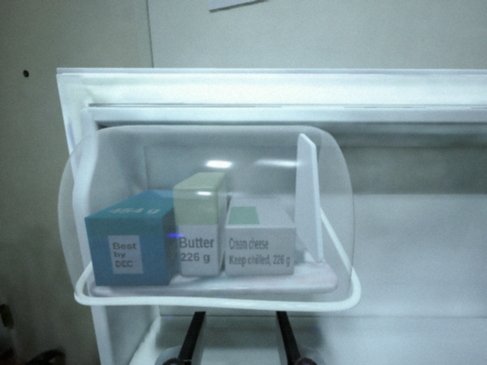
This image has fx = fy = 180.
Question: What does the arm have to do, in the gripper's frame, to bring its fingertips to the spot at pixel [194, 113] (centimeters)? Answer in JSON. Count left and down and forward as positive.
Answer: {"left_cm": 4.3, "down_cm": -16.4, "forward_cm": 3.6}

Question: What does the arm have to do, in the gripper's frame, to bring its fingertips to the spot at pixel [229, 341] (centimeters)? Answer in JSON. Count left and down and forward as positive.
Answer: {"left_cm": 1.7, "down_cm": 11.0, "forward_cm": 11.6}

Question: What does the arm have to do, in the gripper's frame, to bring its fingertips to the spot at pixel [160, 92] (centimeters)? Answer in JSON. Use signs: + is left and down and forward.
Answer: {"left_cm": 8.9, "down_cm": -19.9, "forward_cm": 6.3}

